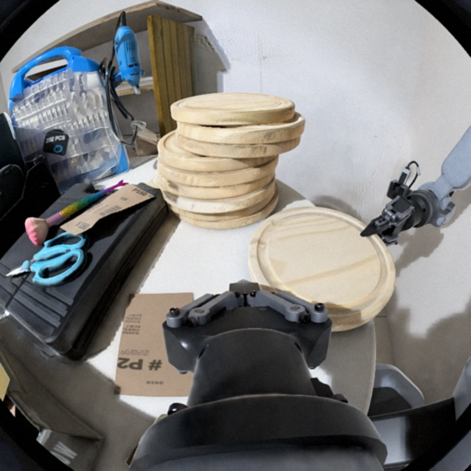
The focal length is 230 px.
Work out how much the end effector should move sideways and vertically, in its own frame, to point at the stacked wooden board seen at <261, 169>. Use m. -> The alignment correction needed for the stacked wooden board seen at <261, 169> in the end effector's frame is 0.029 m right and 0.129 m up.
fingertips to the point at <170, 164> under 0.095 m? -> No.
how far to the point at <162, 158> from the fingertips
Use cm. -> That's about 21.9 cm.
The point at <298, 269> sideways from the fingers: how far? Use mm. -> Estimate: 68 mm right.
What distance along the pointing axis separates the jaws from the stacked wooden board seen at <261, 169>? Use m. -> Approx. 0.098 m.
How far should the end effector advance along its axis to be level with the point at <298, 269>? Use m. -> 0.036 m.
